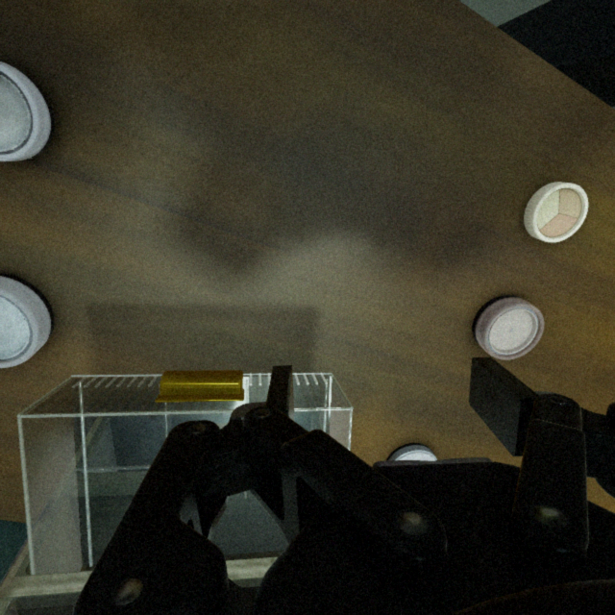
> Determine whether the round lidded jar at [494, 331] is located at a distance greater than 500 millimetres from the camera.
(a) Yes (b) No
b
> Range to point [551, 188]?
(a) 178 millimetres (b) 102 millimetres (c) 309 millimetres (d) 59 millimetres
c
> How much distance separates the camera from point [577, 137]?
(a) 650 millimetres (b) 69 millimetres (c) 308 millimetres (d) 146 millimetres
c
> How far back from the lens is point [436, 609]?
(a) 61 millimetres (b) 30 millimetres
a
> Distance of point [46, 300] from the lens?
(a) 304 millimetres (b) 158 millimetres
a
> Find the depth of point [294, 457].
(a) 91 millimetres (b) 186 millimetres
a
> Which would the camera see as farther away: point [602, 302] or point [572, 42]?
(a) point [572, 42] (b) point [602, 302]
a
